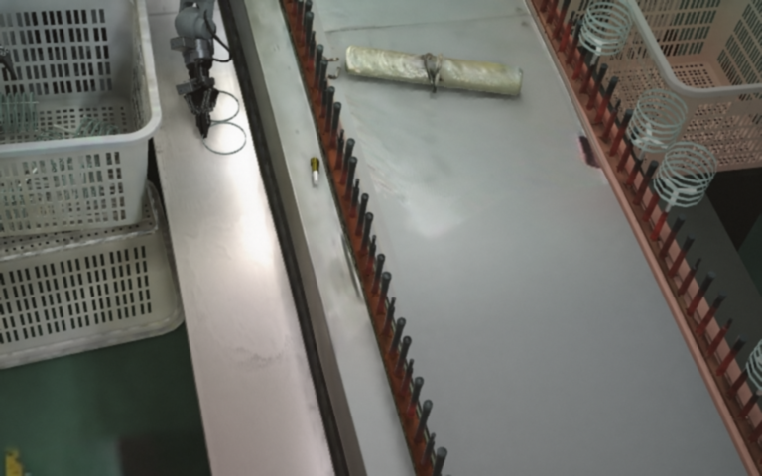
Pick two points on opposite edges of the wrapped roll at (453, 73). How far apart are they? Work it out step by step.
Actual size ≈ 43.8 cm
Endpoints: (345, 64), (522, 80)
Size in the image = √((522 − 345)² + (80 − 64)²) = 178 px
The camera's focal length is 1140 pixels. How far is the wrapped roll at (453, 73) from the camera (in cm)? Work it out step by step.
Depth = focal length × actual size / size in the image = 1140 × 43.8 / 178 = 280.5 cm
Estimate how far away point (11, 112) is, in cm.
324.1
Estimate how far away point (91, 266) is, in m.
3.077
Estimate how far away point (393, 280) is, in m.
2.463
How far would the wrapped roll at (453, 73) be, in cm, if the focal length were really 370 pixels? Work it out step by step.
Depth = focal length × actual size / size in the image = 370 × 43.8 / 178 = 91.0 cm
